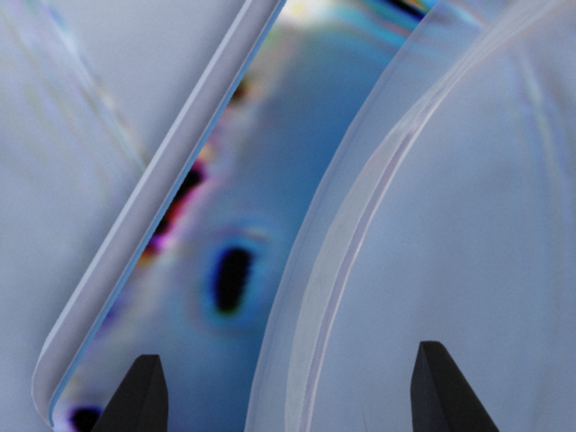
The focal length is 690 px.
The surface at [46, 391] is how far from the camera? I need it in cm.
14.8 centimeters
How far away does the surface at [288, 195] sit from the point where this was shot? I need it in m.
0.152 meters
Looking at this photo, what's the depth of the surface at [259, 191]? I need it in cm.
15.0 centimeters
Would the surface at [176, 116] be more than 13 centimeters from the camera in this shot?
yes
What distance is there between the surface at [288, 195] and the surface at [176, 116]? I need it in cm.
4.8 centimeters
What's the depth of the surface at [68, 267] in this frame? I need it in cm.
17.7 centimeters
